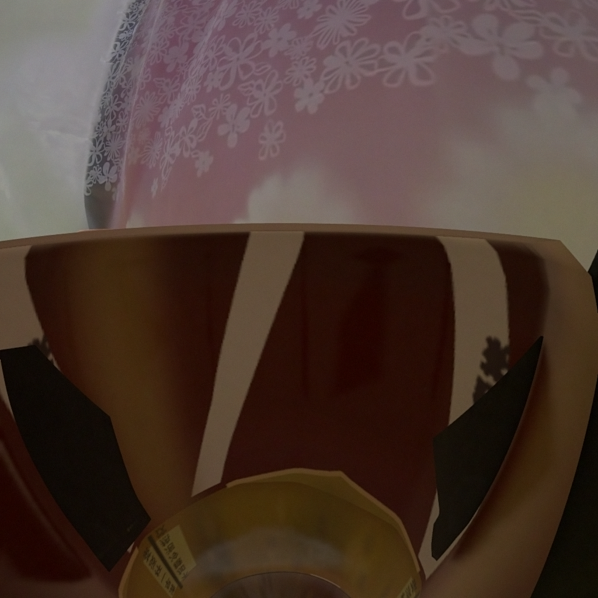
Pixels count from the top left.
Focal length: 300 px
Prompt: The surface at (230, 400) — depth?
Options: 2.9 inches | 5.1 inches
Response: 2.9 inches

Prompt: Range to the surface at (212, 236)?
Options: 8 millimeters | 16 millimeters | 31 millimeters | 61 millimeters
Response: 61 millimeters

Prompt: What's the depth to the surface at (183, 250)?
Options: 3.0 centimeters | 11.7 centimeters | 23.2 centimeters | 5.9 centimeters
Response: 5.9 centimeters

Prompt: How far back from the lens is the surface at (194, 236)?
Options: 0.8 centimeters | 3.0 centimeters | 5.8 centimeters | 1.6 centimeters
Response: 5.8 centimeters

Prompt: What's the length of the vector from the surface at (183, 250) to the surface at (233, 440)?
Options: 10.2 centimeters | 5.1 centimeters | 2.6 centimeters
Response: 5.1 centimeters

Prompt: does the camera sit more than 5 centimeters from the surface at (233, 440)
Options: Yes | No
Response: Yes

